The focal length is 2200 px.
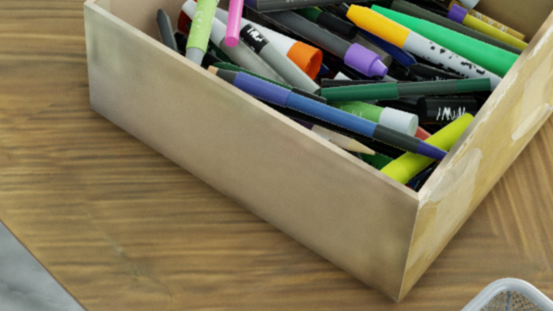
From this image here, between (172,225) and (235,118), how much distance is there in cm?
9.2

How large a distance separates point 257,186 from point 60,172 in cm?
12.6

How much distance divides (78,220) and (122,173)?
0.043m

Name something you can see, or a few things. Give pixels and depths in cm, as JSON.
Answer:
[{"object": "marker", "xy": [198, 49], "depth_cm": 135.3}, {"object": "pen", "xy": [347, 92], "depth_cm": 134.7}]

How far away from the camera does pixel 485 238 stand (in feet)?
4.466

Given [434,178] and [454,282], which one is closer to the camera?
[434,178]

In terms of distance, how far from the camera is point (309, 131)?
126.6 cm

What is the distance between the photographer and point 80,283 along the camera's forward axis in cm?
132.2

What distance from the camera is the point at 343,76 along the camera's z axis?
4.508 feet

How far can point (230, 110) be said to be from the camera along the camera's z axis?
1.294m

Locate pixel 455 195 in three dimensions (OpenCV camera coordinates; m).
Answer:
(0.106, 0.024, 1.306)

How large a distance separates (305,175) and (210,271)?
0.091 metres

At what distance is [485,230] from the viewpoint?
53.72 inches

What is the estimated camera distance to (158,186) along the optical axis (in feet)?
4.480

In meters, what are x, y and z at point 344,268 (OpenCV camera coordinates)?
(0.041, 0.069, 1.338)

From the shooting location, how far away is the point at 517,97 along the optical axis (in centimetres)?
132.4
